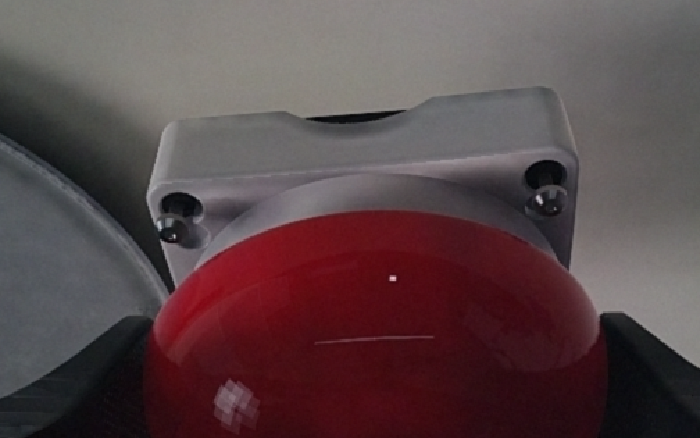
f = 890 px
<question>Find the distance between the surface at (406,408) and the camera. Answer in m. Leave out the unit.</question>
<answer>0.137</answer>
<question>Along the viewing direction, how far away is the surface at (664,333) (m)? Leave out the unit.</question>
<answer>0.294</answer>
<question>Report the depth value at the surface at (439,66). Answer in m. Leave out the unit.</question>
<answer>0.231</answer>
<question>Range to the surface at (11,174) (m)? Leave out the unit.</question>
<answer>0.253</answer>
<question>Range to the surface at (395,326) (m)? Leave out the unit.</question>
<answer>0.138</answer>
